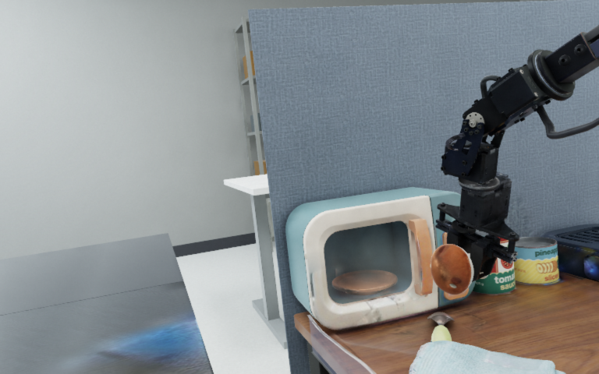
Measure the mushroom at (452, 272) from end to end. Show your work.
Real size ~ 5.1 cm
Opposite edges: (452, 244), (452, 294)
Size in the image = 294 - 244 = 50 px
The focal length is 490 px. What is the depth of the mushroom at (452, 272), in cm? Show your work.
Distance = focal length * real size / size in the image = 490 * 5.1 / 50 = 50.0 cm
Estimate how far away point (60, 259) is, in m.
1.014
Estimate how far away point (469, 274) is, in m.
0.494
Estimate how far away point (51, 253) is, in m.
1.085
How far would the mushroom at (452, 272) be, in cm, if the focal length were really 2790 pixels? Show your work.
Distance = focal length * real size / size in the image = 2790 * 5.1 / 50 = 284.6 cm
